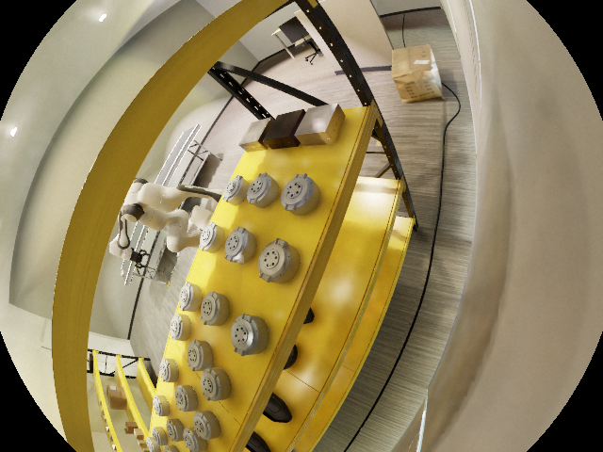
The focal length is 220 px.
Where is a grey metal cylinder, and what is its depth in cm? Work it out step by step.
Location: (299, 191)
Edge pixels: (286, 210), (314, 182)
Apparent size = √((314 − 286)² + (210 − 182)²) = 40 px
Actual size ≈ 9.1 cm
Depth = focal length × actual size / apparent size = 220 × 9.1 / 40 = 50.0 cm
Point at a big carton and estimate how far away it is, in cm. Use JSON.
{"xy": [425, 78], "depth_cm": 138.7}
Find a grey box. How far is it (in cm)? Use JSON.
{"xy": [317, 128], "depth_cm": 53.7}
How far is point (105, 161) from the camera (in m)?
0.15
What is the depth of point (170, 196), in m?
0.82
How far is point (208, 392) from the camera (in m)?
0.41
